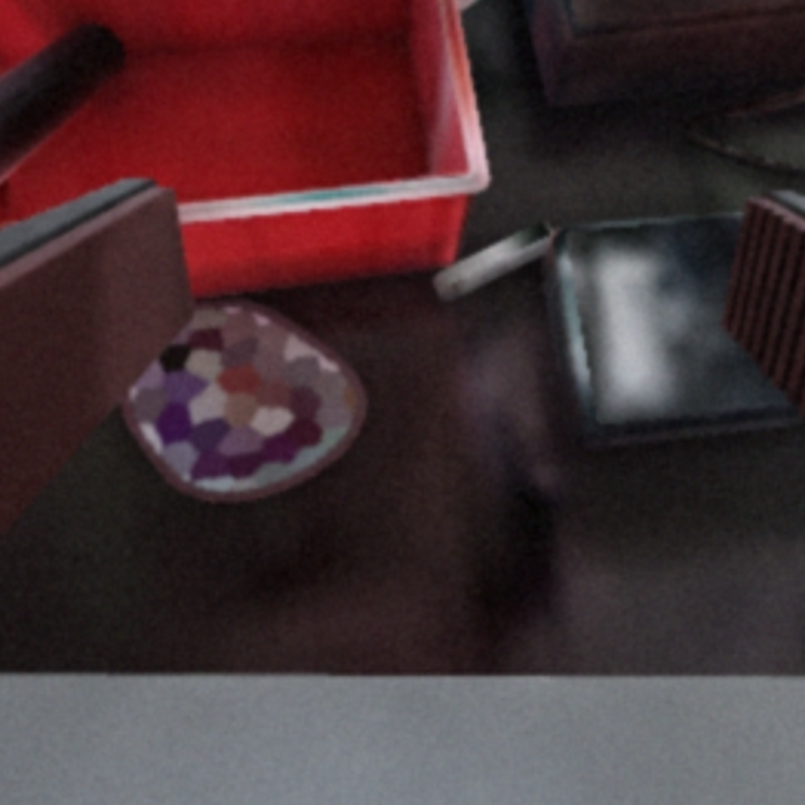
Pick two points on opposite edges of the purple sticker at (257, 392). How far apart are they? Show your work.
Actual size ≈ 5.5 cm
Endpoints: (181, 491), (305, 332)
Apparent size = √((305 − 181)² + (491 − 332)²) = 202 px
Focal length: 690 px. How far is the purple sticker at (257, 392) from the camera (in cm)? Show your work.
Distance from the camera = focal length × actual size / apparent size = 690 × 5.5 / 202 = 18.8 cm
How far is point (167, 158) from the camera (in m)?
0.21
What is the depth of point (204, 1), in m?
0.20
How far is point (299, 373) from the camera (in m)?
0.20
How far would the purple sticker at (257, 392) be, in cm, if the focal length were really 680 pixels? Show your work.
Distance from the camera = focal length × actual size / apparent size = 680 × 5.5 / 202 = 18.5 cm
